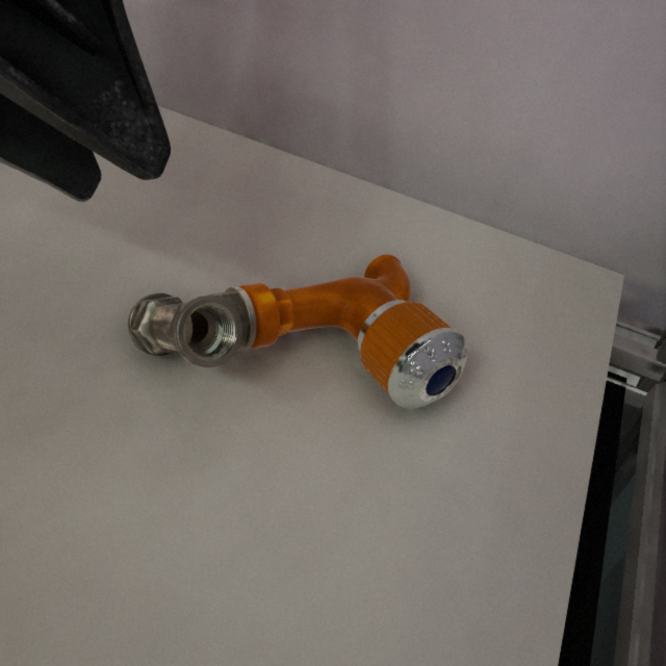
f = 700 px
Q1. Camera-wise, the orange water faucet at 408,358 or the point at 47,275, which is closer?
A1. orange water faucet at 408,358

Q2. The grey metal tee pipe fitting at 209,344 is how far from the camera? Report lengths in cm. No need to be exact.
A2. 27

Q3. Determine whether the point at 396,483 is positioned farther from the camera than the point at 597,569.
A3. no

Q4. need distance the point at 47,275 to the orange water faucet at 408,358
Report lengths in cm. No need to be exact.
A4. 17

